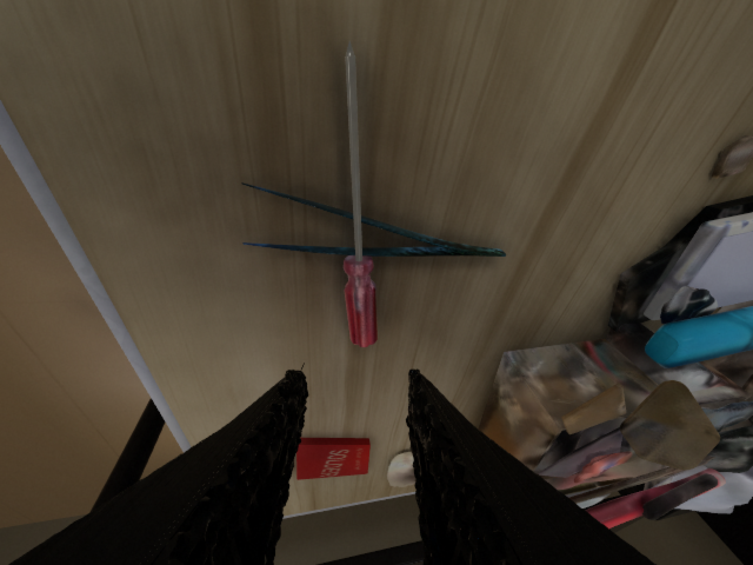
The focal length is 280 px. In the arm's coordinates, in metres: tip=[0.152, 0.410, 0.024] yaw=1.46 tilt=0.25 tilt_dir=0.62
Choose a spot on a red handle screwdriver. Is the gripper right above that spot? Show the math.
Red handle screwdriver: at (360, 270)
Going straight down, the gripper lands at: (343, 290)
Error right in the image ≈ 0.007 m
Error up in the image ≈ 0.022 m
Image right, in the arm's axes = (cos(yaw), sin(yaw)) = (cos(1.46), sin(1.46)) = (0.111, 0.994)
Image up, in the arm's axes = (-sin(yaw), cos(yaw)) = (-0.994, 0.111)
Move = error right · image right + error up · image up = 0.007 · (0.111, 0.994) + 0.022 · (-0.994, 0.111) = (-0.021, 0.009) m
Target = tip + move = (0.152, 0.410) + (-0.021, 0.009) = (0.131, 0.419) m
Length of the move = √((-0.021)² + 0.009²) = 0.023 m
Lined up (within 0.02 m)? 0.023 ≥ 0.02, so no
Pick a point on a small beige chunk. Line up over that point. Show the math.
Small beige chunk: at (735, 151)
Going straight down, the gripper lands at: (343, 290)
Error right in the image ≈ 0.191 m
Error up in the image ≈ 0.070 m
Image right, in the arm's axes = (cos(yaw), sin(yaw)) = (cos(1.46), sin(1.46)) = (0.111, 0.994)
Image up, in the arm's axes = (-sin(yaw), cos(yaw)) = (-0.994, 0.111)
Move = error right · image right + error up · image up = 0.191 · (0.111, 0.994) + 0.070 · (-0.994, 0.111) = (-0.048, 0.198) m
Target = tip + move = (0.152, 0.410) + (-0.048, 0.198) = (0.104, 0.608) m
Length of the move = √((-0.048)² + 0.198²) = 0.204 m
Lined up already (within 0.02 m)? 0.204 ≥ 0.02, so no
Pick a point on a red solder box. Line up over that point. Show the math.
Red solder box: at (347, 463)
Going straight down, the gripper lands at: (343, 290)
Error right in the image ≈ -0.001 m
Error up in the image ≈ -0.182 m
Image right, in the arm's axes = (cos(yaw), sin(yaw)) = (cos(1.46), sin(1.46)) = (0.111, 0.994)
Image up, in the arm's axes = (-sin(yaw), cos(yaw)) = (-0.994, 0.111)
Move = error right · image right + error up · image up = -0.001 · (0.111, 0.994) + (-0.182) · (-0.994, 0.111) = (0.181, -0.021) m
Target = tip + move = (0.152, 0.410) + (0.181, -0.021) = (0.333, 0.389) m
Length of the move = √(0.181² + (-0.021)²) = 0.182 m
Lined up already (within 0.02 m)? 0.182 ≥ 0.02, so no
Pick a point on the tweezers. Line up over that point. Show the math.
Tweezers: at (431, 252)
Going straight down, the gripper lands at: (343, 290)
Error right in the image ≈ 0.042 m
Error up in the image ≈ 0.024 m
Image right, in the arm's axes = (cos(yaw), sin(yaw)) = (cos(1.46), sin(1.46)) = (0.111, 0.994)
Image up, in the arm's axes = (-sin(yaw), cos(yaw)) = (-0.994, 0.111)
Move = error right · image right + error up · image up = 0.042 · (0.111, 0.994) + 0.024 · (-0.994, 0.111) = (-0.019, 0.044) m
Target = tip + move = (0.152, 0.410) + (-0.019, 0.044) = (0.133, 0.454) m
Length of the move = √((-0.019)² + 0.044²) = 0.048 m
Lined up already (within 0.02 m)? 0.048 ≥ 0.02, so no
